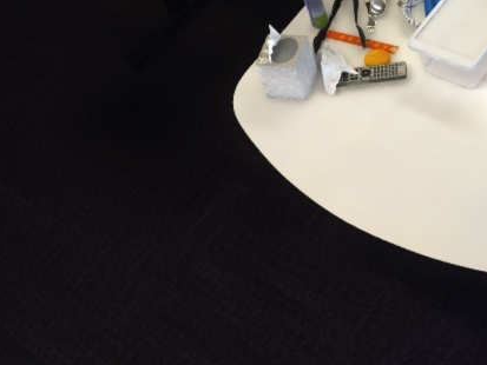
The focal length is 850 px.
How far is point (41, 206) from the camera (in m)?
3.236
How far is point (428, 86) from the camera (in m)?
2.178
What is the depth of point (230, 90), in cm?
339.5
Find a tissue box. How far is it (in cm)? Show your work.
Position in the image: (283, 55)
Opposite edges: (277, 98), (295, 35)
Size in the image = √((295 - 277)² + (98 - 35)²) = 66 px
Real size ≈ 18.0 cm
Depth = focal length · real size / size in the image = 850 · 18.0 / 66 = 231.8 cm
